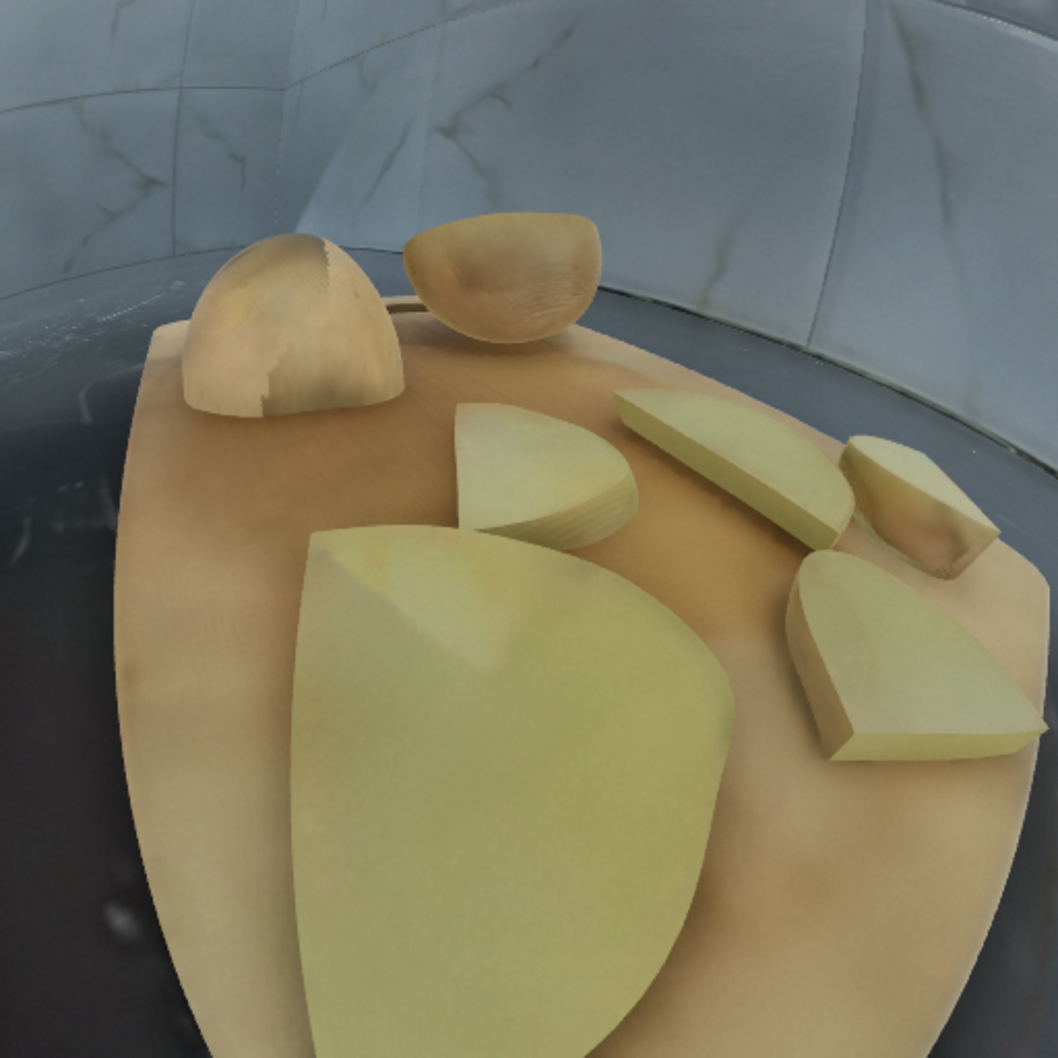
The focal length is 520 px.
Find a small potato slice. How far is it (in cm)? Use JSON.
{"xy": [511, 492], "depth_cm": 6.8}
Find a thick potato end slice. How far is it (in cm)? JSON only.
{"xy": [922, 534], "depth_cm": 7.2}
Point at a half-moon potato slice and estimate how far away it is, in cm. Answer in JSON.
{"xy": [804, 486], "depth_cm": 7.7}
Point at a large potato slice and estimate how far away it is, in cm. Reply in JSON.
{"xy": [507, 722], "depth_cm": 3.7}
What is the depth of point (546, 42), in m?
0.335
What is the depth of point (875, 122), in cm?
21.7
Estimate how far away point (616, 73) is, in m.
0.316
